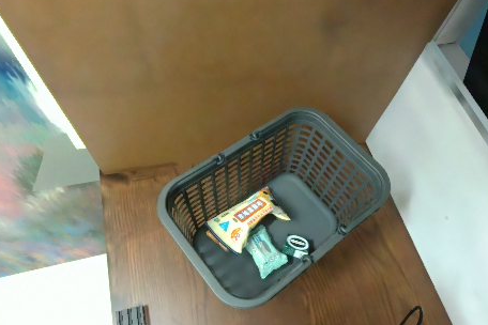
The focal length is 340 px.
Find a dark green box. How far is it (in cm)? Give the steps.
Position in the image: (293, 246)
Edges: (284, 242), (309, 250)
Span in pixels = √((309 − 284)² + (250 − 242)²) = 26 px
Real span ≈ 6.4 cm
Depth = focal length × real span ÷ span in pixels = 340 × 6.4 ÷ 26 = 83.7 cm
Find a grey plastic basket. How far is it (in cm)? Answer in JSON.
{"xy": [238, 280], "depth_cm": 85.1}
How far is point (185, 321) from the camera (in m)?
0.824
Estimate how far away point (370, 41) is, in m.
0.739
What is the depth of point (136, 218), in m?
0.932
